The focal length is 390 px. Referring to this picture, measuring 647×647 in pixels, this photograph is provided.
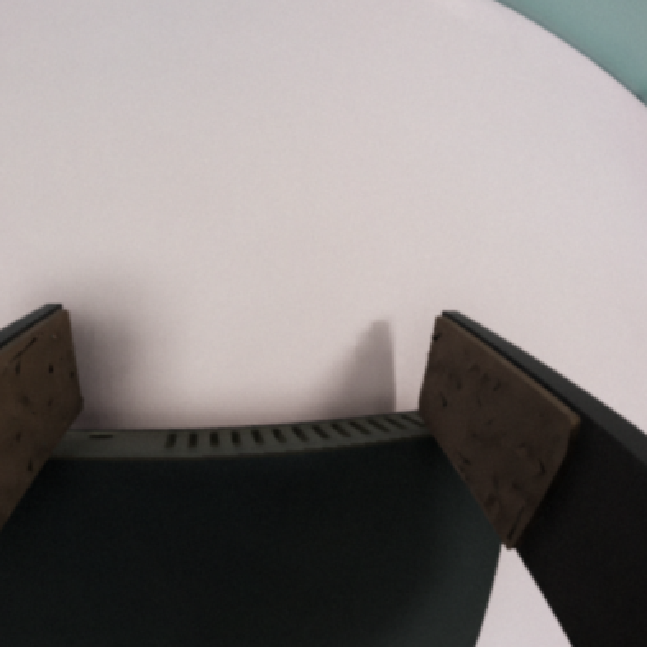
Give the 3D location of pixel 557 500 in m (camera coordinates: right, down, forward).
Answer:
(0.034, 0.024, 0.045)

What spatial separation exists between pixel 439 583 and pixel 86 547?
0.088 metres

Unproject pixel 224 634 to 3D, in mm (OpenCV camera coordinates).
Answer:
(-20, 74, 69)

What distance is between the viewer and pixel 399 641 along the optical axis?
0.269ft

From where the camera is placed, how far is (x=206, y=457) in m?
0.071

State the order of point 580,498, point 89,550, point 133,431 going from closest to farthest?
point 580,498 → point 89,550 → point 133,431

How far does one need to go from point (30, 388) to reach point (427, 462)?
84 millimetres

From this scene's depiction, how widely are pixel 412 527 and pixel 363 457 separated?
0.024 m

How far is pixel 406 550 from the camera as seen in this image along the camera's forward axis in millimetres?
82

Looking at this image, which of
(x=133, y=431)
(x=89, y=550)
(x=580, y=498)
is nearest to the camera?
(x=580, y=498)

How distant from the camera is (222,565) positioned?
0.230 ft

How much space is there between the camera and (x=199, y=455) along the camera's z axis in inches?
2.80

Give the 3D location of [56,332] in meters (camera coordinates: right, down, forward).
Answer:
(-0.052, 0.002, 0.063)

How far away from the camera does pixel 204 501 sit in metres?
0.070

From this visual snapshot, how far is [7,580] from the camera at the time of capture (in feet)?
0.180

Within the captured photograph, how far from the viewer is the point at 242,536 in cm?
7.2

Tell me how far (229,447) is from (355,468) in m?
0.027

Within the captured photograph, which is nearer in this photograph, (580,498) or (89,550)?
(580,498)

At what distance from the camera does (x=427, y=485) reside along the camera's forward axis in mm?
84

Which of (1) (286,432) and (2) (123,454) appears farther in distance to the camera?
(1) (286,432)

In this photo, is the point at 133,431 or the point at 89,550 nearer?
the point at 89,550

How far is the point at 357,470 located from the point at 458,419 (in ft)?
0.079

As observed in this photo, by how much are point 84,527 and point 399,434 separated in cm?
7.2
